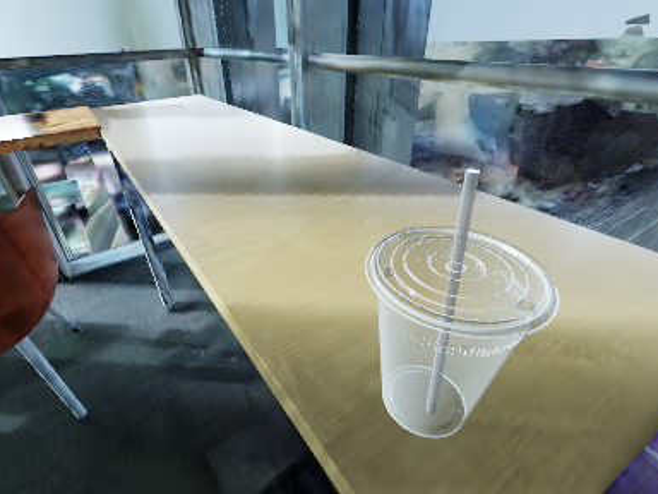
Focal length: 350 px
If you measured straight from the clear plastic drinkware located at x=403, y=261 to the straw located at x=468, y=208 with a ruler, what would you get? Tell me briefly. Looks like 4.4 centimeters.
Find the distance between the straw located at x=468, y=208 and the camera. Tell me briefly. About 18.5 centimeters.
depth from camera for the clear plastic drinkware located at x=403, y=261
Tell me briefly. Close to 20.3 centimeters.
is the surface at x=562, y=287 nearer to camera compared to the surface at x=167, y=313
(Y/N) Y.
